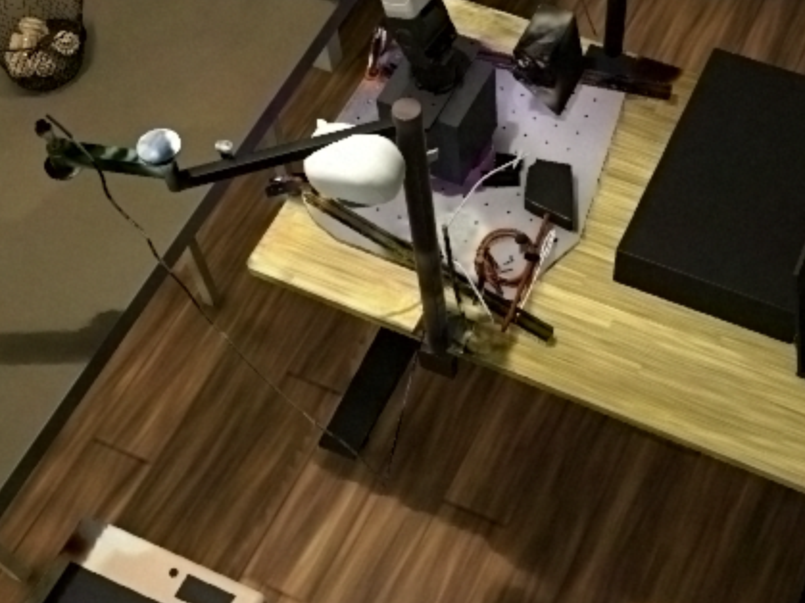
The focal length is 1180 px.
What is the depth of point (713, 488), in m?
2.51
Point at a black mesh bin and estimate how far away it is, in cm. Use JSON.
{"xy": [75, 68], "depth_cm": 186.4}
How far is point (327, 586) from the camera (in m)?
2.41
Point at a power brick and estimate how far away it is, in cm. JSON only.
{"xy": [550, 198], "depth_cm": 191.4}
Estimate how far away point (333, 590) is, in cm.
240.6
